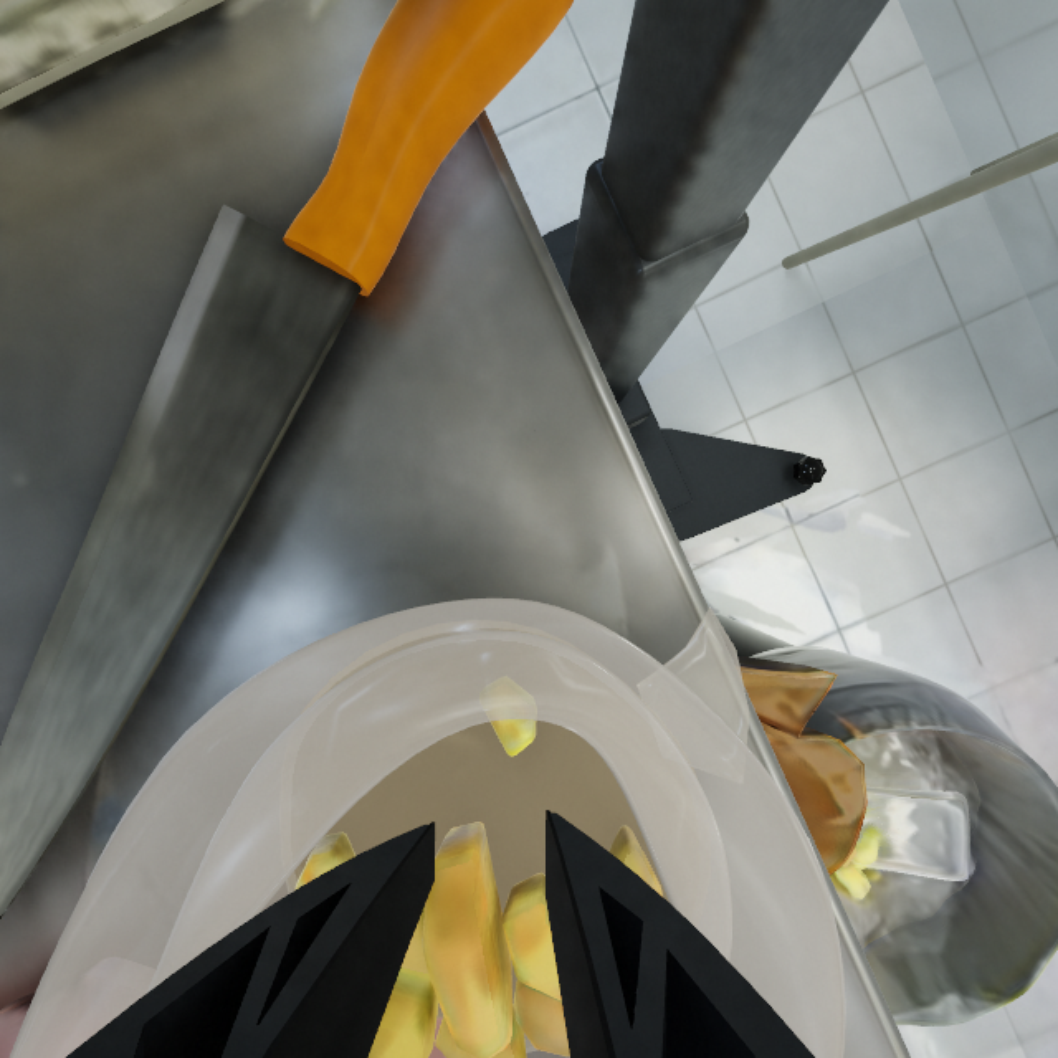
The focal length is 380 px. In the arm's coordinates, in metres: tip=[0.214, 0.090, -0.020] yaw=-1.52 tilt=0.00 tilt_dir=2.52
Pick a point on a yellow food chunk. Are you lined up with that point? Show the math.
Yellow food chunk: at (478, 948)
Spot straight below the gripper: (504, 723)
Gap right in the image ≈ -0.007 m
Gap up in the image ≈ -0.053 m
Image right, in the arm's axes = (cos(yaw), sin(yaw)) = (cos(-1.52), sin(-1.52)) = (0.051, -0.999)
Image up, in the arm's axes = (-sin(yaw), cos(yaw)) = (0.999, 0.051)
Move = gap right * image right + gap up * image up = -0.007 * (0.051, -0.999) + (-0.053) * (0.999, 0.051) = (-0.053, 0.004) m
Goal = tip + move = (0.214, 0.090) + (-0.053, 0.004) = (0.161, 0.094) m
Distance to move = sqrt((-0.053)^2 + 0.004^2) = 0.053 m
Lined up (within 0.02 m)? 0.053 >= 0.02, so no
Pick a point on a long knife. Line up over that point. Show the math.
Long knife: at (159, 546)
Spot straight below the gripper: (504, 723)
Gap right in the image ≈ -0.103 m
Gap up in the image ≈ 0.052 m
Image right, in the arm's axes = (cos(yaw), sin(yaw)) = (cos(-1.52), sin(-1.52)) = (0.051, -0.999)
Image up, in the arm's axes = (-sin(yaw), cos(yaw)) = (0.999, 0.051)
Move = gap right * image right + gap up * image up = -0.103 * (0.051, -0.999) + 0.052 * (0.999, 0.051) = (0.047, 0.106) m
Goal = tip + move = (0.214, 0.090) + (0.047, 0.106) = (0.261, 0.196) m
Distance to move = sqrt(0.047^2 + 0.106^2) = 0.116 m
Lined up before moving (within 0.02 m)? 0.116 >= 0.02, so no
